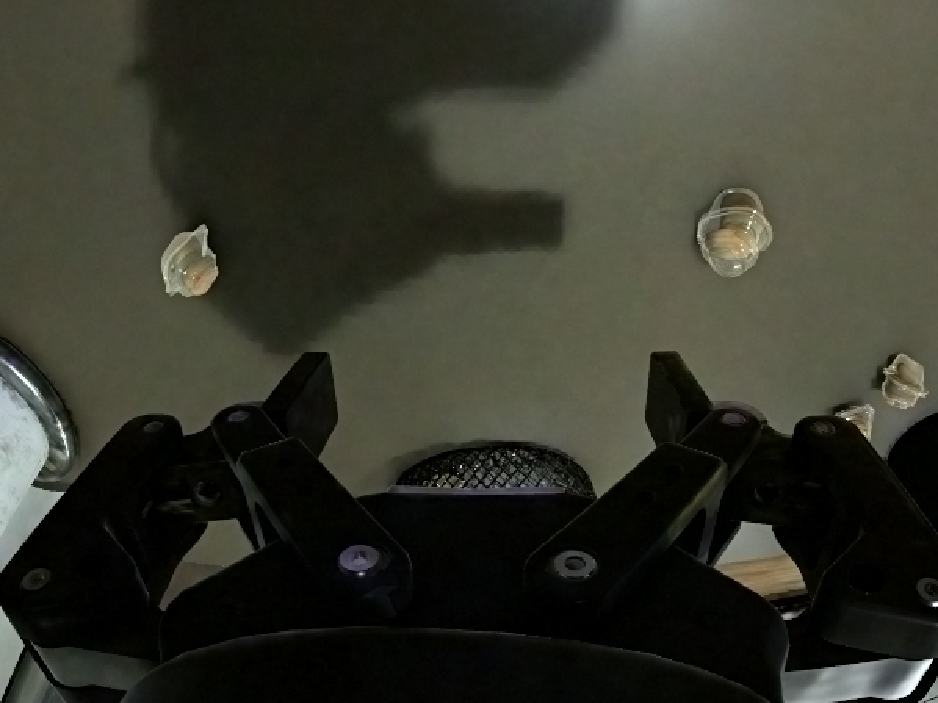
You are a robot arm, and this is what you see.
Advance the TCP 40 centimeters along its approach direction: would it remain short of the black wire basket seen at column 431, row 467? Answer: Nope.
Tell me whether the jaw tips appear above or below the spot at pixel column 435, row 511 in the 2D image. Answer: In the 2D image, the jaw tips are above the spot at pixel column 435, row 511.
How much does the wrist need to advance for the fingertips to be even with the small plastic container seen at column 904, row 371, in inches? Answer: About 7.1 inches, forward only.
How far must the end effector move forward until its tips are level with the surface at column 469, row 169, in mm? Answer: Estimated 168 millimeters.
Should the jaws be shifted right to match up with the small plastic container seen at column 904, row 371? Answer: Yep.
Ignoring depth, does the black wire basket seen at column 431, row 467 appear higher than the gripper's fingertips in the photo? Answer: Nope.
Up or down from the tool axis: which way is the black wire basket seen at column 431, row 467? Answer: For pointing at the black wire basket seen at column 431, row 467, the required vertical shift in the gripper frame is down.
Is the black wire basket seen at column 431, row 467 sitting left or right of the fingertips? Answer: Easy: left.
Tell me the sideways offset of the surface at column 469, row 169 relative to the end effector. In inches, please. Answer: 0.7 inches to the left to line up with the surface at column 469, row 169.
